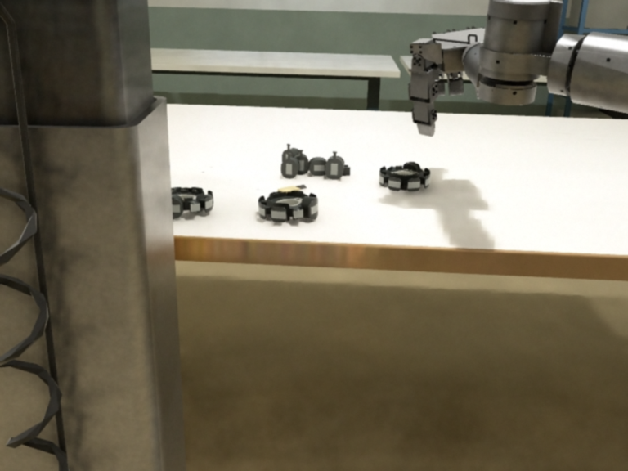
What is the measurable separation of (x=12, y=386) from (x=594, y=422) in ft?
5.72

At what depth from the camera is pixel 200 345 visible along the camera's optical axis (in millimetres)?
2168

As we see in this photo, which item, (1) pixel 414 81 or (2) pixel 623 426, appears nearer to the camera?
(1) pixel 414 81

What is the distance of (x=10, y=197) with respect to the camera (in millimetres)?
389

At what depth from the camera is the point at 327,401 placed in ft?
6.20

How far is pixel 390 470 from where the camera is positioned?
5.314 ft

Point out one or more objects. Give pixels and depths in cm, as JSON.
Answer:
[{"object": "dark grey rounded drum", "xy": [291, 163], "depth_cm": 107.9}, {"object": "black segmented ring", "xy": [304, 206], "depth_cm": 88.2}]

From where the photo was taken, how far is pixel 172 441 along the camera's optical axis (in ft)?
1.87

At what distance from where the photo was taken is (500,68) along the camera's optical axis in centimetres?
68.8

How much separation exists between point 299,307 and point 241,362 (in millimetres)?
439

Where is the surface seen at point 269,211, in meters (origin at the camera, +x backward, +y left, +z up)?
(-0.887, 0.061, 0.033)

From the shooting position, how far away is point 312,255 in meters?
0.82

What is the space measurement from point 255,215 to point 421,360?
4.442ft

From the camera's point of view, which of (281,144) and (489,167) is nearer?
(489,167)

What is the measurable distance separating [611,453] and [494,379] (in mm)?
403

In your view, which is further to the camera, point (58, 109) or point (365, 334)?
point (365, 334)

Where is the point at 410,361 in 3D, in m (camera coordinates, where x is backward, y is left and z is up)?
(-2.103, -0.316, -0.412)

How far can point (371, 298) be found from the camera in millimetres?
2531
